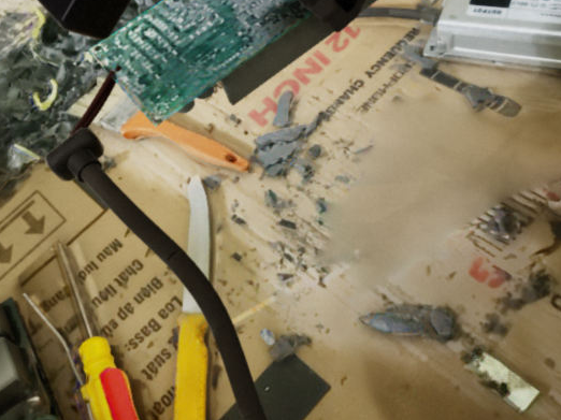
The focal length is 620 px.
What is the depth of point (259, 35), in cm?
28.9
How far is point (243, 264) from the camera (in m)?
0.455
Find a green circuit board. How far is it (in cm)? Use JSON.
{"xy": [221, 2], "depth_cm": 30.9}
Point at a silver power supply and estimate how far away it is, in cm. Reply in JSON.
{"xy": [492, 10], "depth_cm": 49.6}
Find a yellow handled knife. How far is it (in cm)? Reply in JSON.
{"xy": [185, 392], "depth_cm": 39.7}
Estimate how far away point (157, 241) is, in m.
0.263
